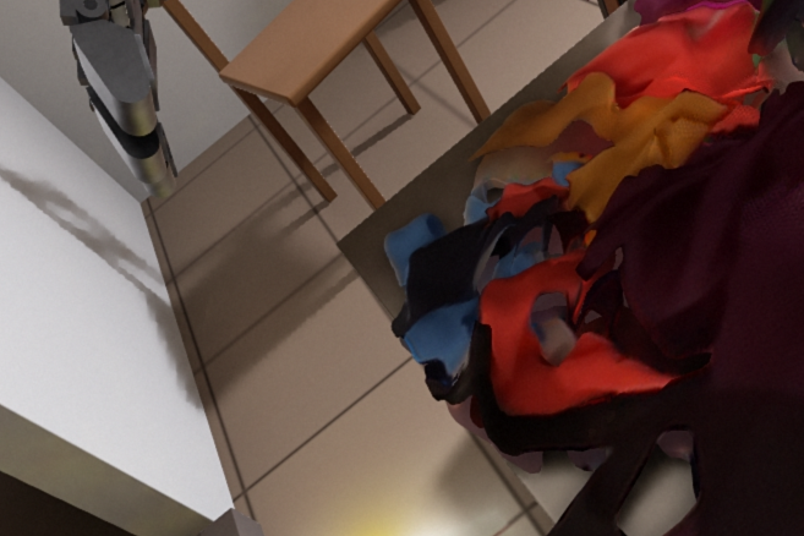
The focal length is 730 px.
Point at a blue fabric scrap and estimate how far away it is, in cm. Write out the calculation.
Pixel: (395, 251)
Edge pixels: (391, 265), (433, 214)
Size in pixels = sqrt((433 - 391)**2 + (265 - 214)**2) = 66 px
Actual size ~ 3.7 cm
Distance from the camera = focal length * actual size / size in pixels = 730 * 3.7 / 66 = 40.9 cm
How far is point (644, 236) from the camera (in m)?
0.289
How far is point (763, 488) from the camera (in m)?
0.236
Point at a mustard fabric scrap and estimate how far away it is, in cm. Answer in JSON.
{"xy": [596, 111], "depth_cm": 36.6}
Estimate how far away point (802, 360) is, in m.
0.243
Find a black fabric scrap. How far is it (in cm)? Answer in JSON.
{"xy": [447, 269], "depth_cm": 37.6}
